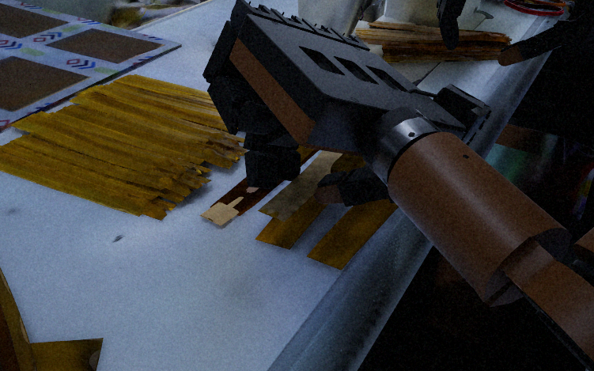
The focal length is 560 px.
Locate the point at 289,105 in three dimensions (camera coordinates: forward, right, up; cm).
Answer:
(32.9, -0.5, 4.7)

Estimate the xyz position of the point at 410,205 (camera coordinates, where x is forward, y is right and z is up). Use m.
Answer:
(0.300, 0.060, -0.011)

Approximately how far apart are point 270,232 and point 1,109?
0.382 m

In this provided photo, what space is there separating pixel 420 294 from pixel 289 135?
3.843ft

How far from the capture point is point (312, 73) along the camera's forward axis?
0.328m

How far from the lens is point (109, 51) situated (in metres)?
0.812

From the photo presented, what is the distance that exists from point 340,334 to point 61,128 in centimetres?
39.3

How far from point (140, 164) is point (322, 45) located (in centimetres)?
24.9

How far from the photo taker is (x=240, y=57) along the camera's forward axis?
1.249 feet

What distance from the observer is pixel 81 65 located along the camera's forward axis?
76.7cm

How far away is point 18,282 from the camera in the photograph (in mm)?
438

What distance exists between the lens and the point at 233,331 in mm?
406

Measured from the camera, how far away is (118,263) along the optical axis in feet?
1.508

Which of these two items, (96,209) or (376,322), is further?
(96,209)

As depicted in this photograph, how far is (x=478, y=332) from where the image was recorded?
4.338 ft

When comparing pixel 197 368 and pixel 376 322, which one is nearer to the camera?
pixel 197 368

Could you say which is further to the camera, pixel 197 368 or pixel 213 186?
pixel 213 186
